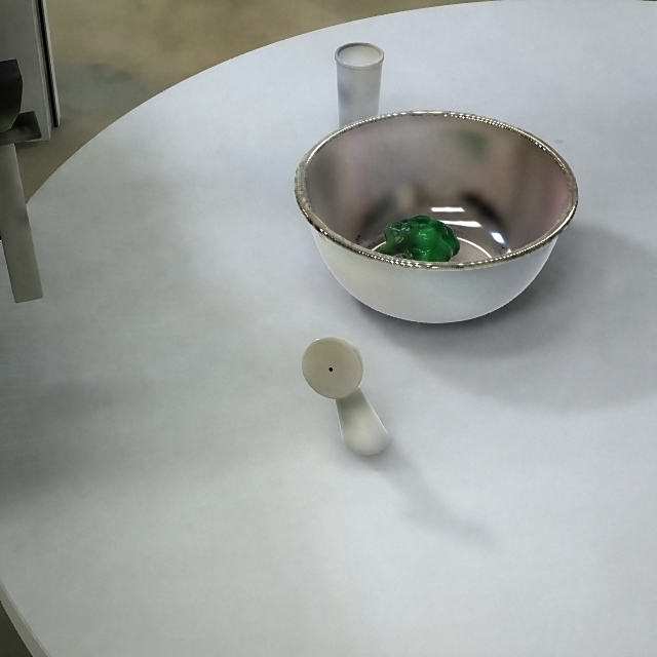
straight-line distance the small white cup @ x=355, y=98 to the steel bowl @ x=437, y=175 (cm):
10
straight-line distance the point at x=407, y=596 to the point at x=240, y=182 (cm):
41
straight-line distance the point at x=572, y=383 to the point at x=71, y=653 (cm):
35
